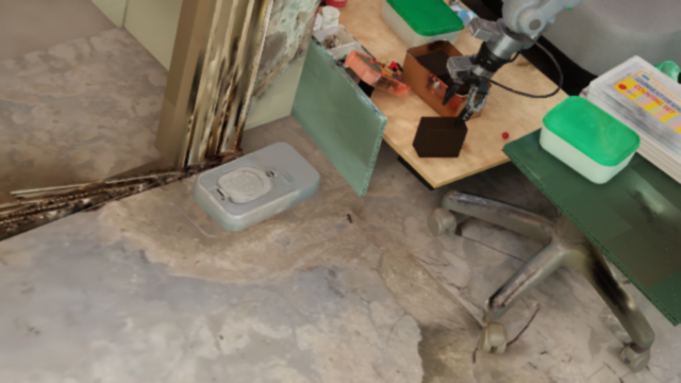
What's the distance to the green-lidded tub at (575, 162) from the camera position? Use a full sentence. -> Relative to the camera, the green-lidded tub at (575, 162) sits at a depth of 3.26 m.
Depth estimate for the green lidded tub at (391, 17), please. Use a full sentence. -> The green lidded tub at (391, 17) lies at roughly 3.92 m from the camera.
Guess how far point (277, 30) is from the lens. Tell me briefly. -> Point (277, 30) sits 3.59 m from the camera.
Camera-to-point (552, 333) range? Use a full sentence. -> From the viewpoint of this photo, point (552, 333) is 3.47 m away.
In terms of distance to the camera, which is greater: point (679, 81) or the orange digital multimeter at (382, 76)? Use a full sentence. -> Measured from the camera, the farther of point (679, 81) and the orange digital multimeter at (382, 76) is point (679, 81).
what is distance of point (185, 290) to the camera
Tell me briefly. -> The distance between the lens and point (185, 290) is 3.35 m.
